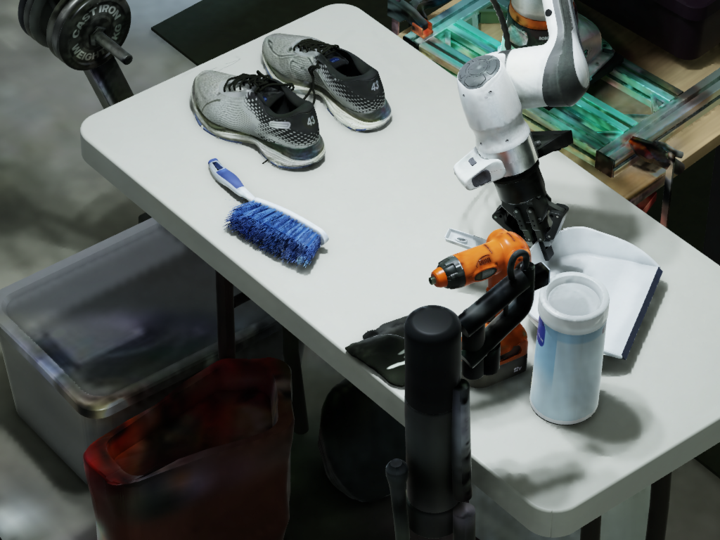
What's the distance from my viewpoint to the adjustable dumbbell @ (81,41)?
Roughly 5.11 meters from the viewpoint.
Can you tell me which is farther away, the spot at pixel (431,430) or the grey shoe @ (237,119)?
The grey shoe @ (237,119), by depth.
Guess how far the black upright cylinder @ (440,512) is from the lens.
Estimated at 4.19 meters.
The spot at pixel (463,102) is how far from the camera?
Approximately 4.32 meters.
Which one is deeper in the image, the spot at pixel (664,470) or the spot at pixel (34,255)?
The farther one is the spot at pixel (34,255).
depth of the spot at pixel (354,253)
Somewhere near 4.57 meters.
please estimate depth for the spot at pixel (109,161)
Its depth is about 4.76 meters.
